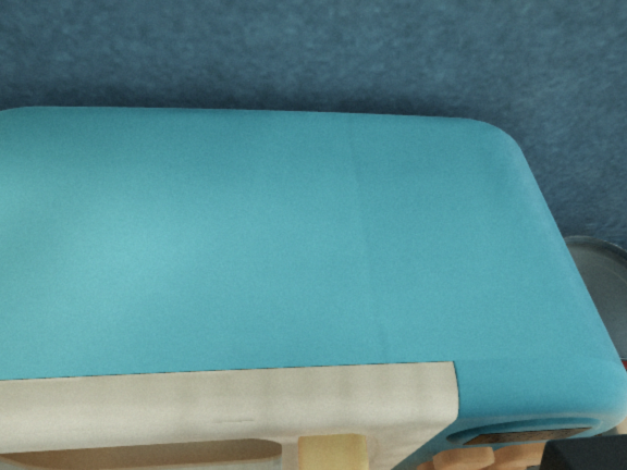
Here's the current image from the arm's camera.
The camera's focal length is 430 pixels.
| depth at point (506, 247) | 12.1cm |
| straight-line distance point (444, 462) to point (506, 247) | 7.1cm |
| spatial distance point (136, 292) to point (616, 260) | 21.5cm |
| distance camera to point (136, 292) | 10.6cm |
